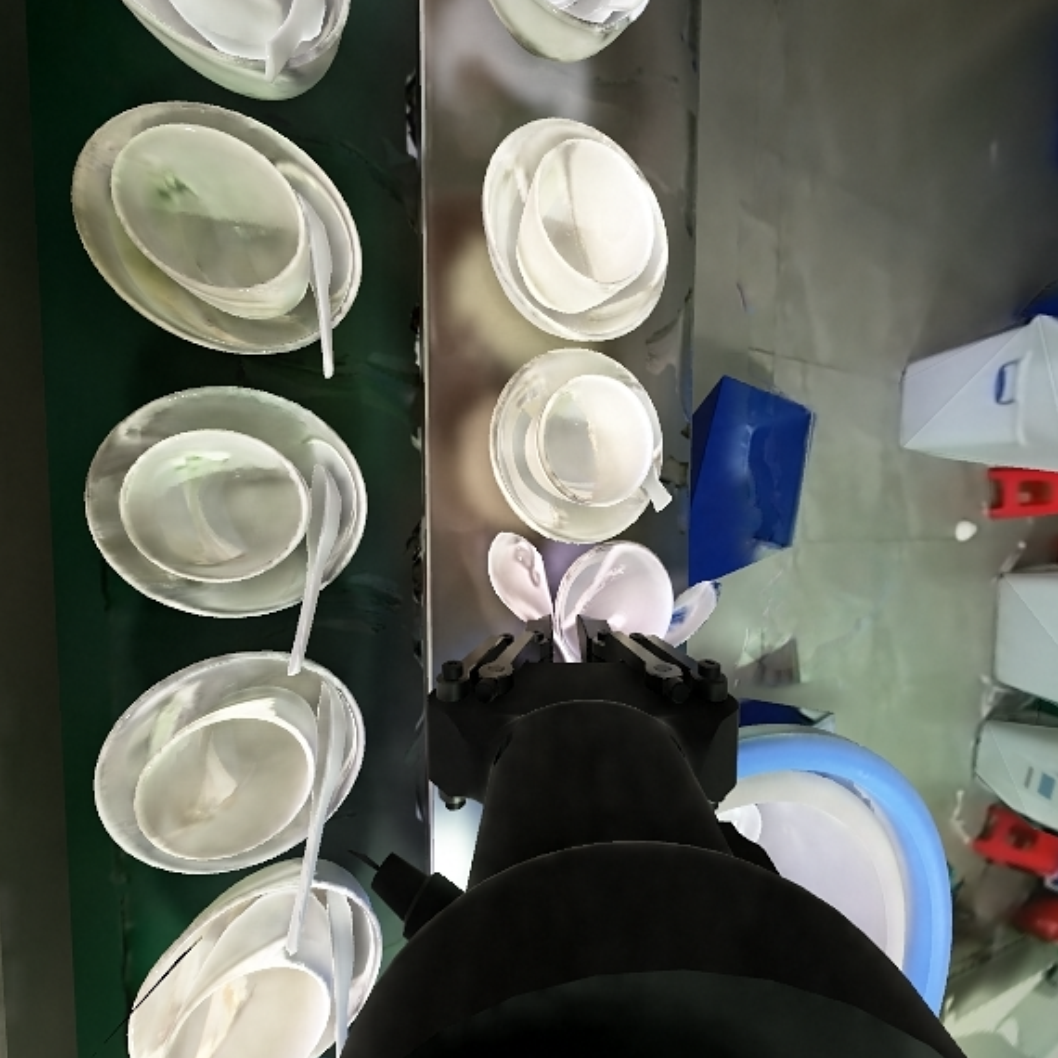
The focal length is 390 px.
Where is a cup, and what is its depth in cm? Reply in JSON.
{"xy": [581, 210], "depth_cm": 23.0}
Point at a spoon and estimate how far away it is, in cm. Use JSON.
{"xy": [325, 539], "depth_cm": 20.8}
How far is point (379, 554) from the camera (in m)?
0.264
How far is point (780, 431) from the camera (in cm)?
127.1
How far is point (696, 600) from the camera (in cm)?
30.9
